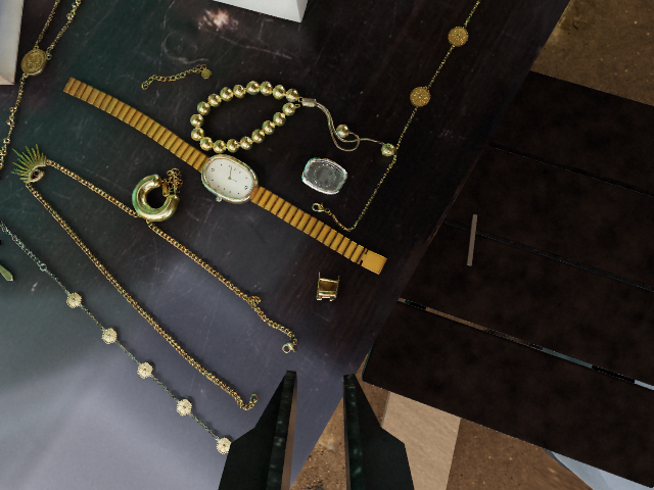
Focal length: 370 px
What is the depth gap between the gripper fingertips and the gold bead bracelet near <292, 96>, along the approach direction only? 11.2 centimeters
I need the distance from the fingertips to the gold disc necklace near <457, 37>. 18.8 centimeters
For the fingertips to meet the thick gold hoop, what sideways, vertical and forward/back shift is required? left by 9.5 centimeters / up by 4.4 centimeters / forward by 9.4 centimeters
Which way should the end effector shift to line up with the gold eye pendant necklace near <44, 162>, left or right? left
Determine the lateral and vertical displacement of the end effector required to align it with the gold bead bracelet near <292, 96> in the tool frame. left by 1.6 centimeters / up by 8.8 centimeters
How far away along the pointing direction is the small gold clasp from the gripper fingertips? 6.9 centimeters
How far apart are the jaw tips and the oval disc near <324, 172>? 11.0 centimeters
